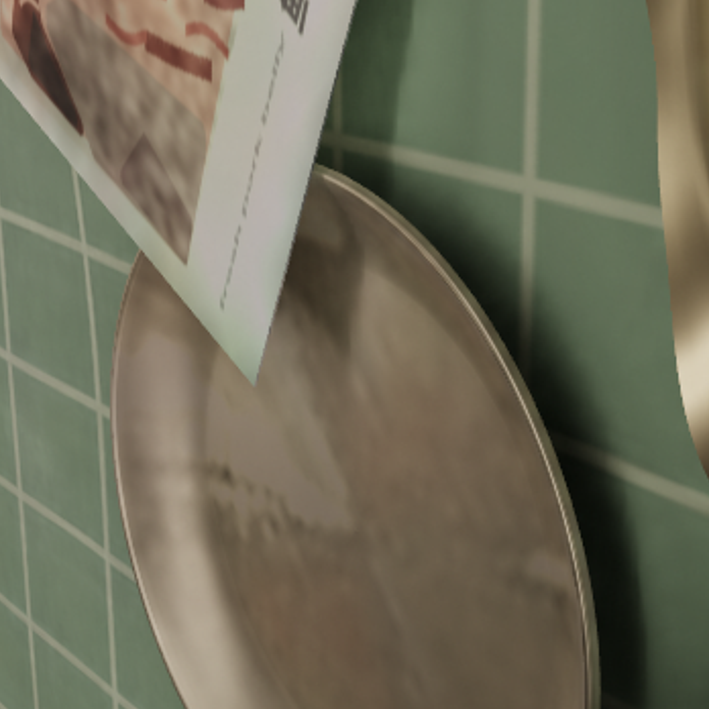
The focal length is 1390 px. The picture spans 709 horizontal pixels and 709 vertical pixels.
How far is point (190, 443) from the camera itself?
0.297m

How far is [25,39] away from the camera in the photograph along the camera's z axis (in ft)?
1.021

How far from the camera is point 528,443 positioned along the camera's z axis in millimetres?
212

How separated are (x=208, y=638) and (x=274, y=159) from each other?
0.117 m

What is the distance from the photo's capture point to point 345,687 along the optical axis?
27.0 cm

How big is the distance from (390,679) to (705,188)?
6.56 inches

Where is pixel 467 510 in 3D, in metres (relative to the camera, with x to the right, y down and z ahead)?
(0.019, 0.026, 0.229)

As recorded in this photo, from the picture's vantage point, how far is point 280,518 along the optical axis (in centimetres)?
27.7

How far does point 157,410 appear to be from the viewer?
0.297 metres

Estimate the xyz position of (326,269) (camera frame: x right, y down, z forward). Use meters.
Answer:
(-0.005, -0.015, 0.247)

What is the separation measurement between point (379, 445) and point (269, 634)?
64mm

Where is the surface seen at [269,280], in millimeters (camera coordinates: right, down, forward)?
(-14, -12, 231)

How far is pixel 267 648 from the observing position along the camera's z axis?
0.291 m

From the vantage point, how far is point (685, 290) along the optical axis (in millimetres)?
112

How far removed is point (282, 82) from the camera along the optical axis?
22.6cm
